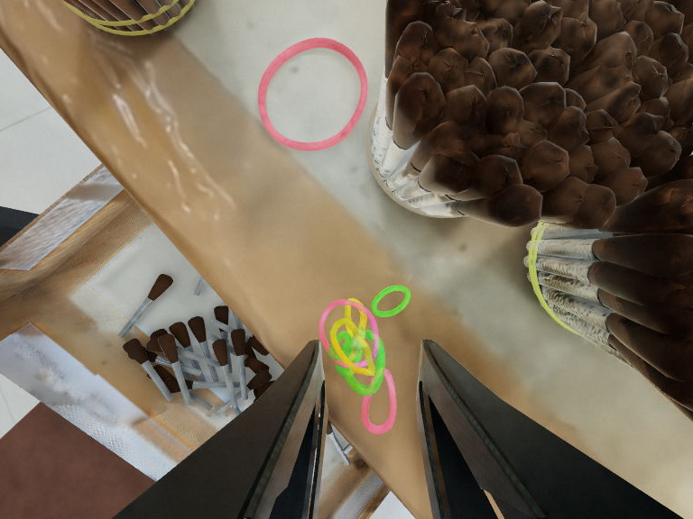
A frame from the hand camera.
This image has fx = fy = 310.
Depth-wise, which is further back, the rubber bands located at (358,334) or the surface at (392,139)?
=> The rubber bands located at (358,334), it's more distant.
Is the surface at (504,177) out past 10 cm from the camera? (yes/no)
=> no
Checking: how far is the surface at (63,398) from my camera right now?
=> 22.9 cm.
